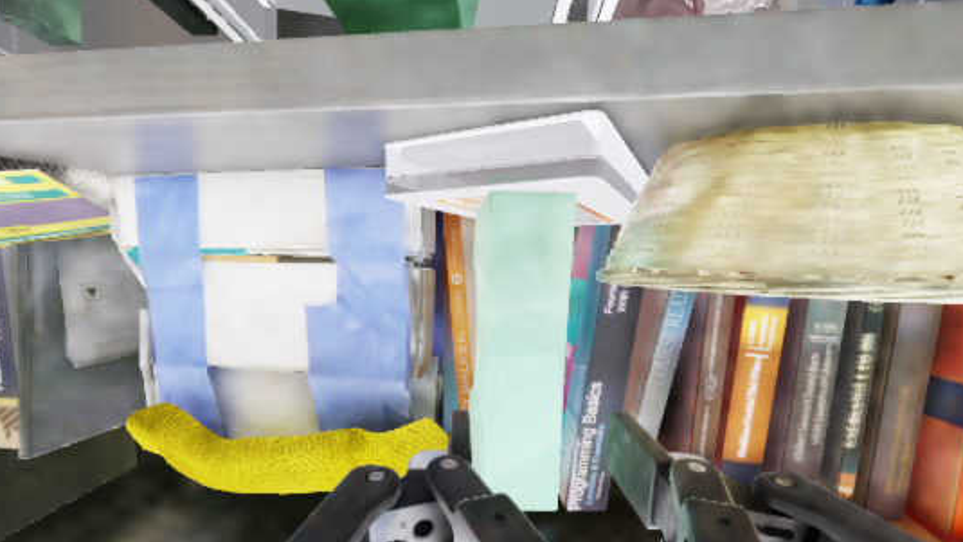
| in-plane offset from the tool axis to the spot at (332, 191) (millimeters; count right and down as positive) | -100, -95 |
| the green block at (528, 386) approach-axis distance ahead of gripper (millimeters) | 35 |
| the green block at (528, 386) vertical misalignment, end effector frame (millimeters; use signs: + is down) | -5 |
| the spot at (332, 191) forward separation from the fingertips along the tool axis (millimeters) | 112 |
